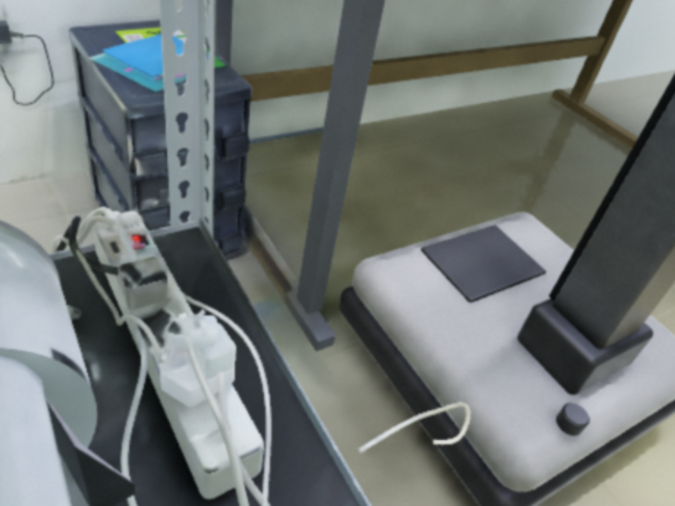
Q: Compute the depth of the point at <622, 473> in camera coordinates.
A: about 1057mm
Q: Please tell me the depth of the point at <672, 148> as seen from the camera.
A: about 696mm
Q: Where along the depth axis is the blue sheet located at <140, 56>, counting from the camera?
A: about 1050mm
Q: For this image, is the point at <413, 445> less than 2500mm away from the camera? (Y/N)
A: Y
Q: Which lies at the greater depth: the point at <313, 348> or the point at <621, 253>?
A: the point at <313, 348>
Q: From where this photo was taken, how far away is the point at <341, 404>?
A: about 1069mm
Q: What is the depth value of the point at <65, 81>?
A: about 1270mm
